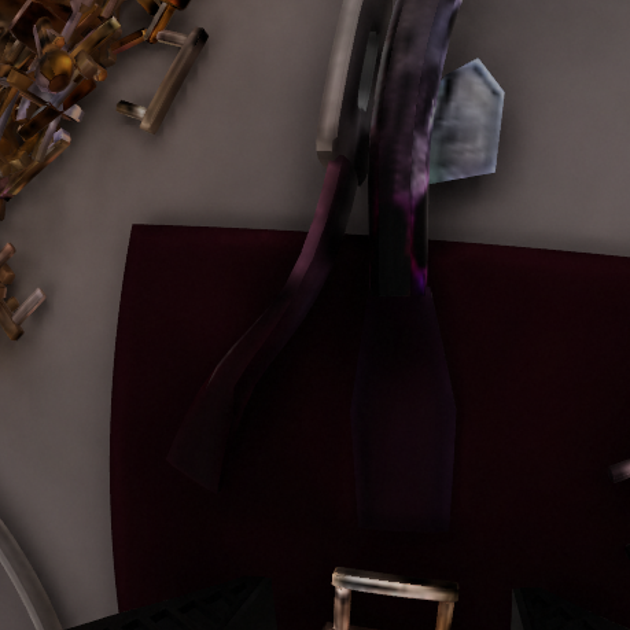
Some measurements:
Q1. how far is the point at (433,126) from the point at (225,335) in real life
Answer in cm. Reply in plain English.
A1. Straight-line distance, the point at (225,335) to the point at (433,126): 5.0 centimetres.

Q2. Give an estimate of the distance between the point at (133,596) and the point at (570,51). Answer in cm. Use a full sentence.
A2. Between the point at (133,596) and the point at (570,51), the distance is 14.2 centimetres.

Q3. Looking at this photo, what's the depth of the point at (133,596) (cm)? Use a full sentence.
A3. In camera coordinates, the point at (133,596) has a depth of 9.6 centimetres.

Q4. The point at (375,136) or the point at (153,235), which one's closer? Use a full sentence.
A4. Of the point at (153,235) and the point at (375,136), the lower depth value goes to the point at (375,136).

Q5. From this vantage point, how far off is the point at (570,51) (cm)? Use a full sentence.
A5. From where the picture was taken, the point at (570,51) is about 8.1 centimetres away.

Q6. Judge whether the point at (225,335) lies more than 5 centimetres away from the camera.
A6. yes

